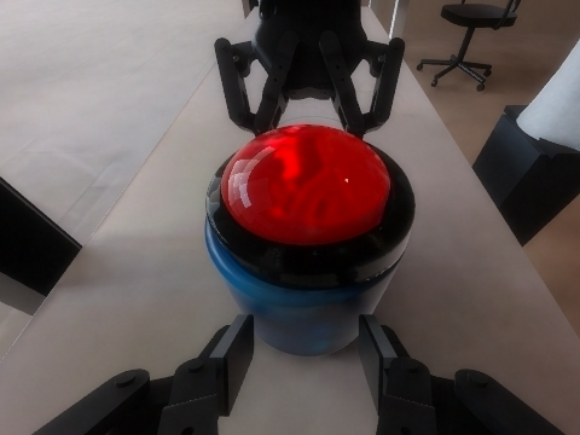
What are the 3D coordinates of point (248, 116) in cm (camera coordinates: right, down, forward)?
(-2.9, -7.5, 19.6)

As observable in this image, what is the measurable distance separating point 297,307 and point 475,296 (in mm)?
158

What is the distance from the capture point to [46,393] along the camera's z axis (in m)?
0.171

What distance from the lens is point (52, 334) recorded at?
0.195 m

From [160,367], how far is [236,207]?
133mm

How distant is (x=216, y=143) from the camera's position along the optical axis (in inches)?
13.44

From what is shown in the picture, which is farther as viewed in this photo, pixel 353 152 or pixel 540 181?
pixel 540 181

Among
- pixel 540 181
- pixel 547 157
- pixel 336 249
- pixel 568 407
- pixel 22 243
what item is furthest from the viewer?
pixel 540 181

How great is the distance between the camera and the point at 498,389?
68mm

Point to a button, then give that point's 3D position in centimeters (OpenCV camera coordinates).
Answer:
[319,241], at (1.2, 0.9, 9.8)

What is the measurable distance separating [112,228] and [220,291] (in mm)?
129

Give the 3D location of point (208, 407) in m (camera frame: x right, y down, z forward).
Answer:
(-0.019, 0.045, 0.064)

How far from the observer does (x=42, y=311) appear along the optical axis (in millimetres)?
207

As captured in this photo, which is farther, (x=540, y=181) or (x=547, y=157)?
(x=540, y=181)

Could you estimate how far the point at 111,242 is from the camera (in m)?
0.245

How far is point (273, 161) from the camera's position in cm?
10.7

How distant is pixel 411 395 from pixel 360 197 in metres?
0.066

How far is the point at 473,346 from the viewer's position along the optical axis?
0.530ft
